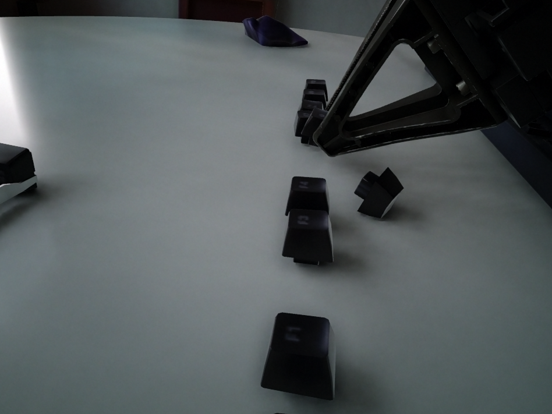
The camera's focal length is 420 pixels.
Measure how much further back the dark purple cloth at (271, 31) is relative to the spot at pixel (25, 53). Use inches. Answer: Close to 4.7 in.
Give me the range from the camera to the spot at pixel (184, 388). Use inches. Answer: Close to 4.0 in.
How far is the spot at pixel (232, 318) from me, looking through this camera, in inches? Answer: It's about 4.8 in away.
